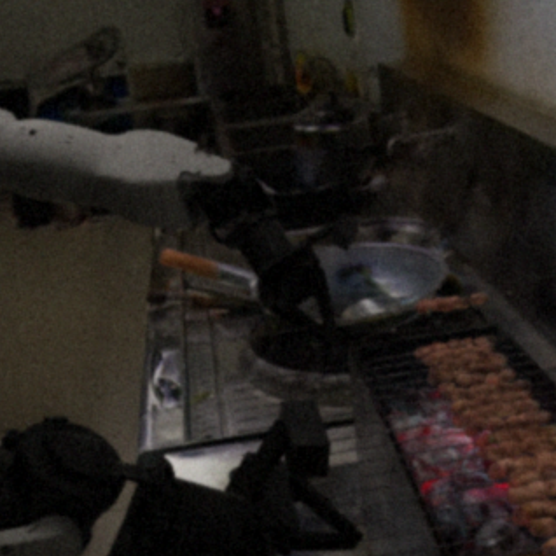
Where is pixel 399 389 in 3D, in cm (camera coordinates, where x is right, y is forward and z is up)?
(14.3, 109.4, -13.0)

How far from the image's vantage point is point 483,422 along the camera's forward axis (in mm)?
892

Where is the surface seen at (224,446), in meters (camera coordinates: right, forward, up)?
(-0.083, 1.425, -0.260)

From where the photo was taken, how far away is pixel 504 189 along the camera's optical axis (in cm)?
180.1

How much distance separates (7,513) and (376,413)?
50.9cm

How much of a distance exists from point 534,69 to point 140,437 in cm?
104.3

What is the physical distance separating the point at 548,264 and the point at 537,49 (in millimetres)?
443

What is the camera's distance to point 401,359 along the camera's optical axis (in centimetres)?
111.4

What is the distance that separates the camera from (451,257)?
2.178 m

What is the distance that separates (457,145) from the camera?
2073mm

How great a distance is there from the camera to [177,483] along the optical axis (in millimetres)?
560

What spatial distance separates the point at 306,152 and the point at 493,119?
1.073 metres

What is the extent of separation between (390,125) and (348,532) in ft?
7.216

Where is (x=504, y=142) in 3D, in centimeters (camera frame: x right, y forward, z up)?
(43.3, 175.5, 26.0)

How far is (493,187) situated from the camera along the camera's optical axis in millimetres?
1863

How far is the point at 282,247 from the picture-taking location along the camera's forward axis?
1049 mm

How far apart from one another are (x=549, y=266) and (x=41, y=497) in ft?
4.220

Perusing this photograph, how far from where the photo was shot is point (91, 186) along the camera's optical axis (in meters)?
1.126
